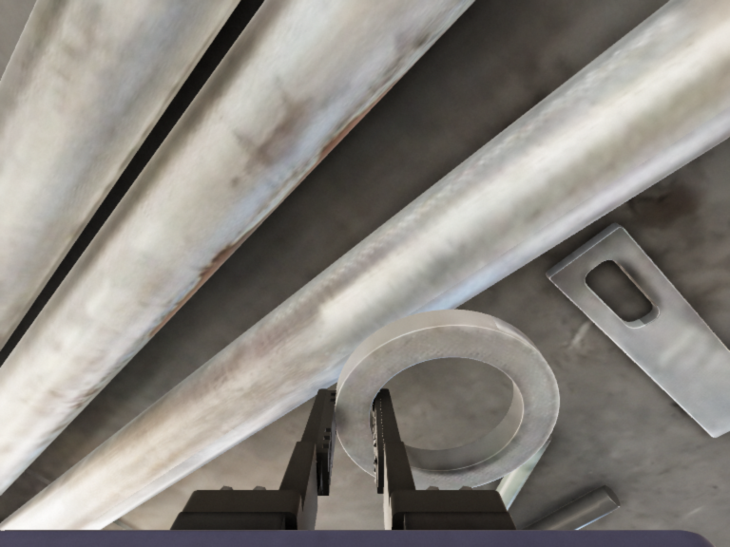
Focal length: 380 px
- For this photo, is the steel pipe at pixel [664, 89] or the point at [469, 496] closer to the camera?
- the point at [469, 496]
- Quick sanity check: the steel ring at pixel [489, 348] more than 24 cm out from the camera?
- nope
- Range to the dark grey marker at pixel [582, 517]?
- 27.2 cm
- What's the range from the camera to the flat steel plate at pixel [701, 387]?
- 22.4 cm
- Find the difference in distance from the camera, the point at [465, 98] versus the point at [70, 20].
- 4.6 cm
